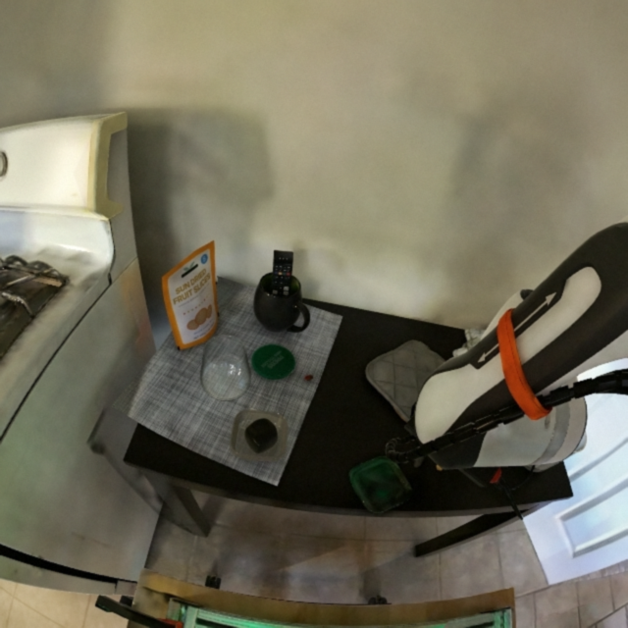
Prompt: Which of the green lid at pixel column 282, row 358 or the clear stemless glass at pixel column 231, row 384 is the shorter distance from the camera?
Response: the clear stemless glass

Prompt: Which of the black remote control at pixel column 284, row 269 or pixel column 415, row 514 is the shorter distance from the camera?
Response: pixel column 415, row 514

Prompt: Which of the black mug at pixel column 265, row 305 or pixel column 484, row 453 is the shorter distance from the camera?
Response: pixel column 484, row 453

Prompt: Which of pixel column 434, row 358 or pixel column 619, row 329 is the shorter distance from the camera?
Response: pixel column 619, row 329

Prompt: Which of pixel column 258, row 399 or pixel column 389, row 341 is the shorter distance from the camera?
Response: pixel column 258, row 399

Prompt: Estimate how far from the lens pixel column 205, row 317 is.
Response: approx. 62.7cm

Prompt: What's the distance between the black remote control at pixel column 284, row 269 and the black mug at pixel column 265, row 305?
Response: approx. 8.4cm

